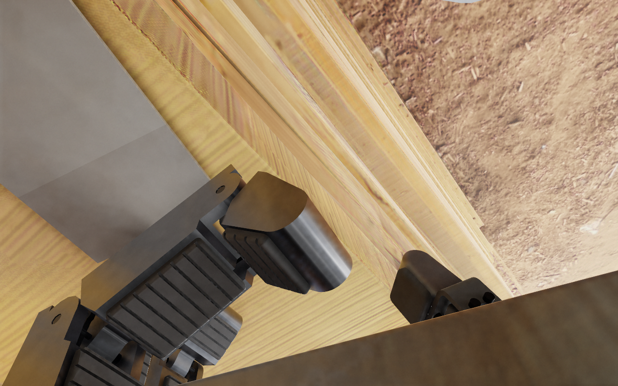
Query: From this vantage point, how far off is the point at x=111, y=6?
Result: 12.8 cm
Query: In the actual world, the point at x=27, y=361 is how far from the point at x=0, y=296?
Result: 11.2 cm
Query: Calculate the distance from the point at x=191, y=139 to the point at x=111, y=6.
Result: 4.9 cm
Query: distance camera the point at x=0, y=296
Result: 18.9 cm
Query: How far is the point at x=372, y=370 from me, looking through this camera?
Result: 4.6 cm
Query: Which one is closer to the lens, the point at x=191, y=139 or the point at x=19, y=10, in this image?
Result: the point at x=19, y=10
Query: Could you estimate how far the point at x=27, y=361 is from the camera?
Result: 10.1 cm
